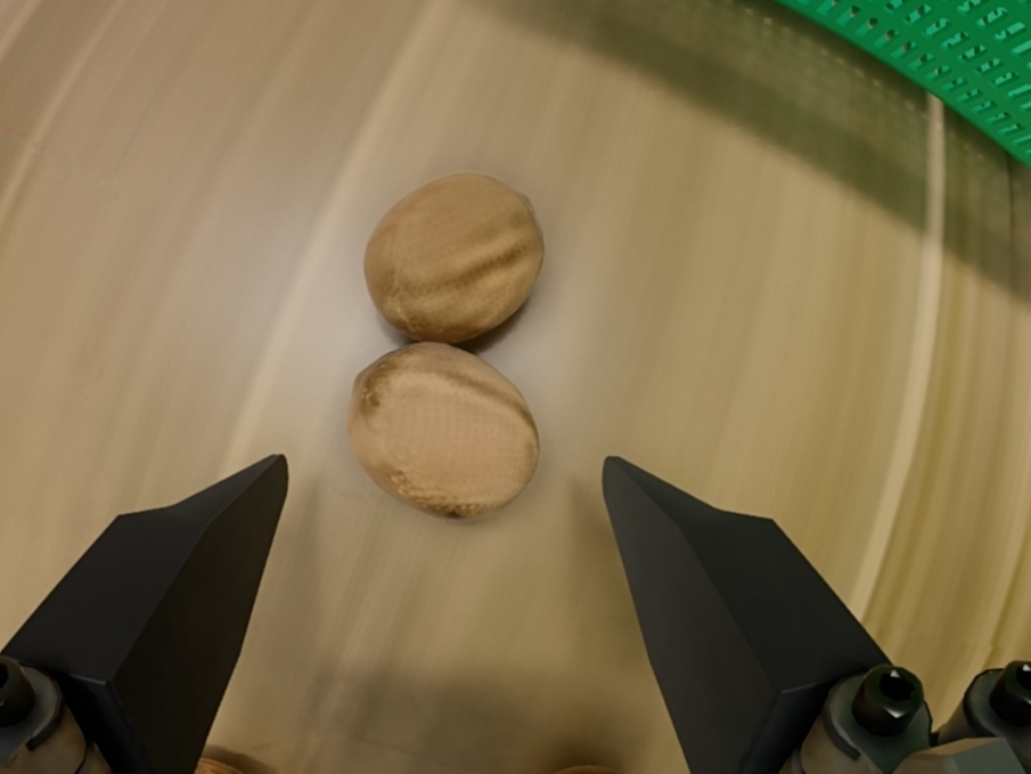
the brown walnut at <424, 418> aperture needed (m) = 0.04
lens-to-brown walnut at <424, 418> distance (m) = 0.10
